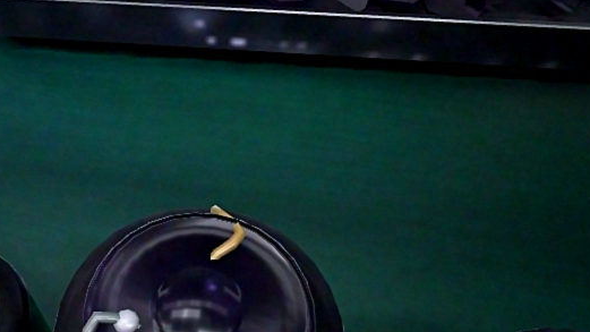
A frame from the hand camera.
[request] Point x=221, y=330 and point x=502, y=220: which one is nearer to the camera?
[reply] point x=221, y=330
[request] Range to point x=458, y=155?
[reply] 35.1 cm
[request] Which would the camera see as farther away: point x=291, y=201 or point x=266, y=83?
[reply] point x=266, y=83
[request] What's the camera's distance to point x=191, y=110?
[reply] 34.4 cm
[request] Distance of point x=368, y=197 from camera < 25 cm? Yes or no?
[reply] no
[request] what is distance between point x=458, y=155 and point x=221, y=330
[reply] 28.2 cm
